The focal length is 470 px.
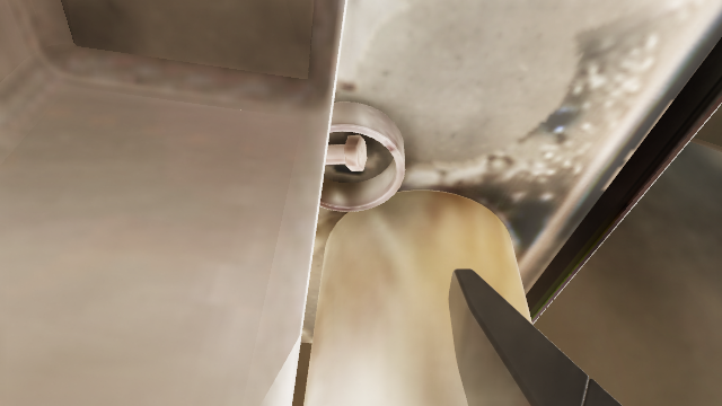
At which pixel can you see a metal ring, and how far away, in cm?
(357, 196), 15.2 cm

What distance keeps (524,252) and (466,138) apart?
0.209 feet

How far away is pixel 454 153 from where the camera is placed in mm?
147

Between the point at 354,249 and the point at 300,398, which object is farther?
the point at 300,398

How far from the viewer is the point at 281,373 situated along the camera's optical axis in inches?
0.68

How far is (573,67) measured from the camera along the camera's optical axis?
12.4cm

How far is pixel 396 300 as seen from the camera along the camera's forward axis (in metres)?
0.128

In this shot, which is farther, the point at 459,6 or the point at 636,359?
the point at 636,359

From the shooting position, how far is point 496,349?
0.073m

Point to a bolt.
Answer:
(340,152)

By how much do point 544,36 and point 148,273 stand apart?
109 millimetres

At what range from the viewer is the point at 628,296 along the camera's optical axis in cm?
44.0

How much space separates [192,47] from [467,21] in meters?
0.074

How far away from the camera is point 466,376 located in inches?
3.53

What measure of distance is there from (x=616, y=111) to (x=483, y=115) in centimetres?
3.7

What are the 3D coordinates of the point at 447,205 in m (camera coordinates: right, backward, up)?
(0.028, -0.153, -0.001)

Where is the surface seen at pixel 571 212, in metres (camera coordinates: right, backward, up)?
(0.074, -0.165, -0.003)

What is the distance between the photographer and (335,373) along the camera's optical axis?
0.123 m

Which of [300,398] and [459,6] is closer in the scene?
[459,6]
